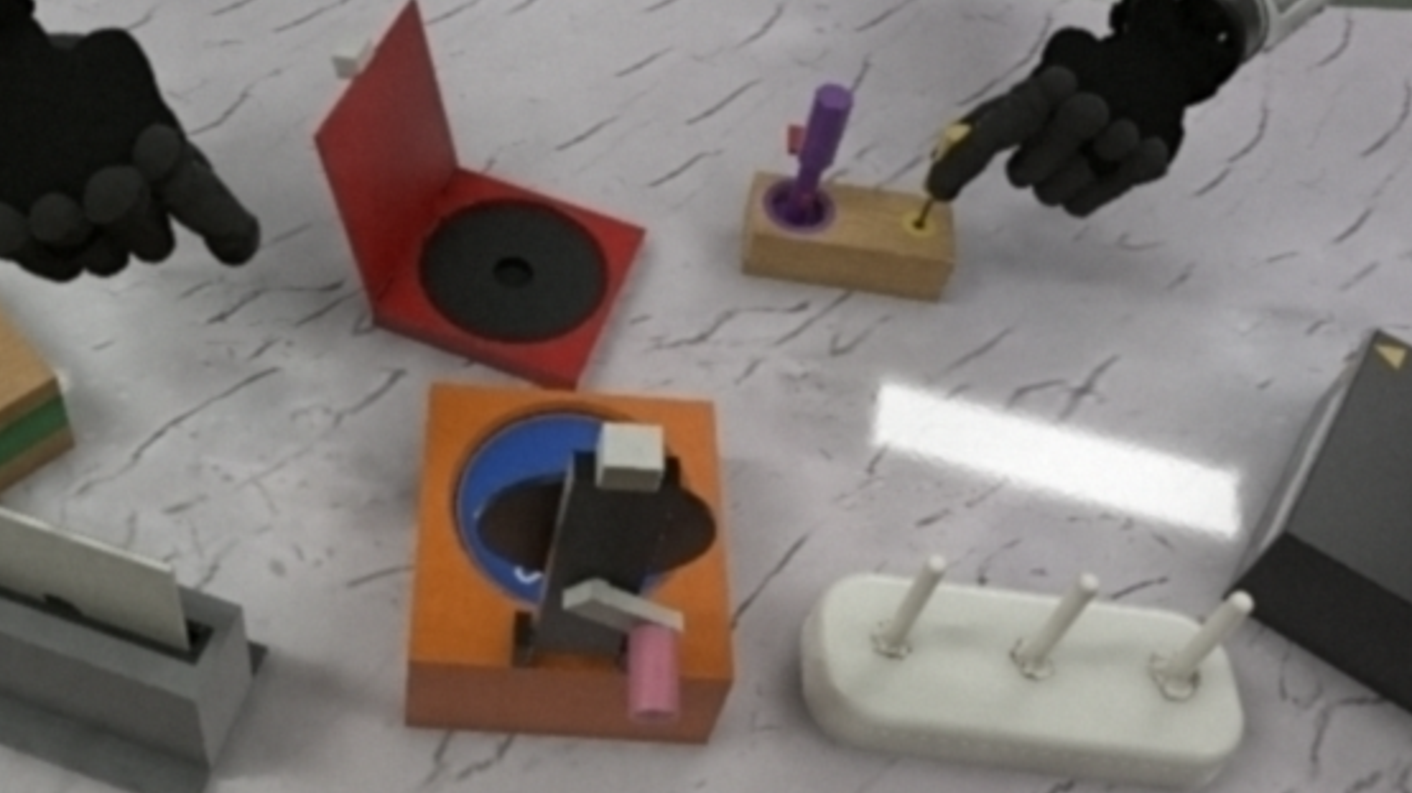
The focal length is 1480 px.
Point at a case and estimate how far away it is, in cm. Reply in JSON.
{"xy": [536, 312], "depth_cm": 92.5}
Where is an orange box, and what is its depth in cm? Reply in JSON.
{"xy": [500, 666], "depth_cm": 69.9}
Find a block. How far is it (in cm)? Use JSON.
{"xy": [860, 243], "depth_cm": 94.2}
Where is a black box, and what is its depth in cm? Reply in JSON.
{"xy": [1362, 541], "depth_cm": 77.9}
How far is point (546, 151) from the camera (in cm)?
103.9
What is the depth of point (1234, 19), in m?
0.859
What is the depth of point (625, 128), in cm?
106.0
